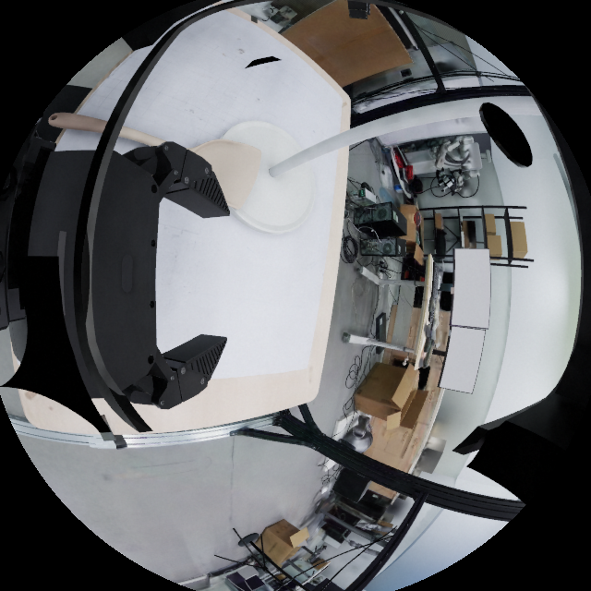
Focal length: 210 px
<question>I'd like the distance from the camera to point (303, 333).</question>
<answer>Looks like 16.1 inches.</answer>
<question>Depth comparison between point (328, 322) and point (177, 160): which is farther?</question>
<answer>Point (328, 322) is farther.</answer>
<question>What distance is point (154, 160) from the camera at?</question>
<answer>It's about 3.1 inches away.</answer>
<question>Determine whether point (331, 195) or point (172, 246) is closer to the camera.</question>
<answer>I'd say point (172, 246).</answer>
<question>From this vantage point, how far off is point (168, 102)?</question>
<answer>I'd estimate 7.0 inches.</answer>
